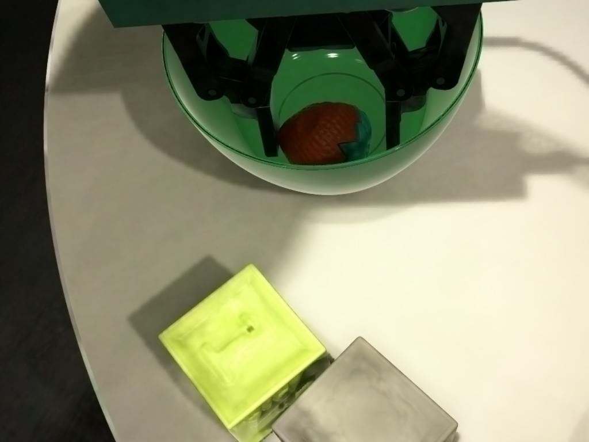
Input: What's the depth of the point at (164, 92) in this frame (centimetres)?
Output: approx. 47.4 centimeters
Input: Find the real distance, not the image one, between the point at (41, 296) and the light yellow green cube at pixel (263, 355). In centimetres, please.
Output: approx. 97.9 centimeters
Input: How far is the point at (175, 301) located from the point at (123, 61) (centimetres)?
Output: approx. 16.2 centimeters
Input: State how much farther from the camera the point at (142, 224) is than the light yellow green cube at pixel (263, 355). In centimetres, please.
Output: approx. 9.3 centimeters
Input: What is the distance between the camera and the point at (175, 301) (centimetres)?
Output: approx. 41.6 centimeters
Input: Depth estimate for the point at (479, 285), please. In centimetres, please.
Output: approx. 40.1 centimeters
